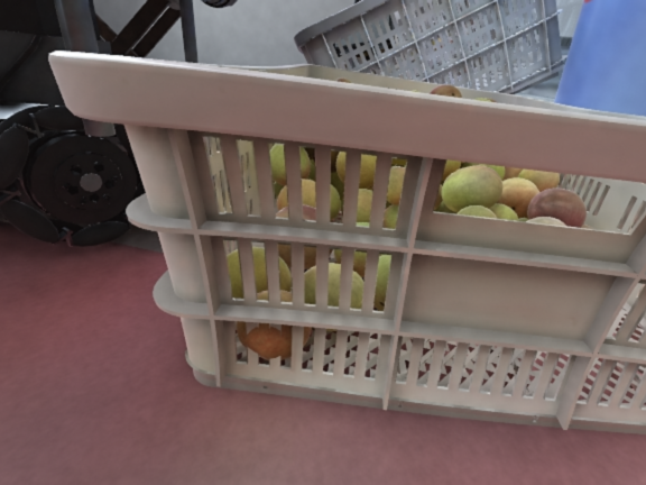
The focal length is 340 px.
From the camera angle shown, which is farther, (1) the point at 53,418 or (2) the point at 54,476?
(1) the point at 53,418

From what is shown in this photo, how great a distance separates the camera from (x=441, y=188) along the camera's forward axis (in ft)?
1.23

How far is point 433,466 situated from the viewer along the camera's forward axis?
7.42 inches

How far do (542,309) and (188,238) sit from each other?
0.19m

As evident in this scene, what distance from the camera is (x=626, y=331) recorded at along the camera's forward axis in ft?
0.58

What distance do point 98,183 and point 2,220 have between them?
15.5cm

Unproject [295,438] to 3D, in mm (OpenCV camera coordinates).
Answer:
(-15, 114, 203)

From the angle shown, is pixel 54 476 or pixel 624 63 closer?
pixel 54 476

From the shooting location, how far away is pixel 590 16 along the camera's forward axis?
489 millimetres

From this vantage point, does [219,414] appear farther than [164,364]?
No

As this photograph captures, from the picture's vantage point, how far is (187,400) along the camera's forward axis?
0.739ft

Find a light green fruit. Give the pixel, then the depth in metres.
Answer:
(465, 179), 0.333 metres

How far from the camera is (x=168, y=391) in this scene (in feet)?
0.76

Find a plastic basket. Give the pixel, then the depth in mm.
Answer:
[566,280], 169 mm

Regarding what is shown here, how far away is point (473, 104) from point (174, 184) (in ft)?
0.43

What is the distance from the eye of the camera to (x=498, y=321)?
187 millimetres

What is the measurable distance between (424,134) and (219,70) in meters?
0.07

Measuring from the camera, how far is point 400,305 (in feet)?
0.59

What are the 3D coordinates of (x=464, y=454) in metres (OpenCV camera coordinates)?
(0.084, 0.124, 0.195)
